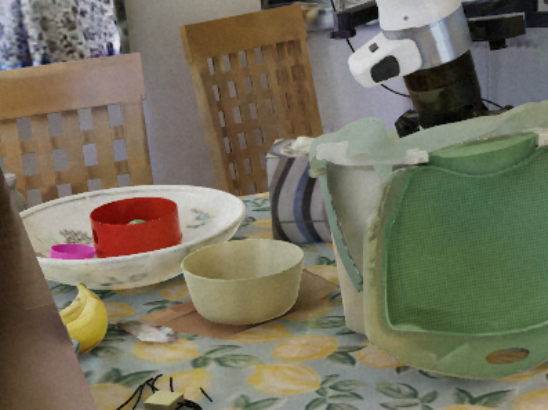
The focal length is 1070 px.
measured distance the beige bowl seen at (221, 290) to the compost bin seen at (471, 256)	307mm
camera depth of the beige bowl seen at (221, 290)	1222mm
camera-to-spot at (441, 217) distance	1052mm
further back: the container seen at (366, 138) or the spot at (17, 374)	the container seen at (366, 138)
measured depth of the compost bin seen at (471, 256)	1057mm
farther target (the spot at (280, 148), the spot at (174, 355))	the spot at (280, 148)
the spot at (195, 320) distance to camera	1277mm
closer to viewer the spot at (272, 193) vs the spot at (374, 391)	the spot at (374, 391)
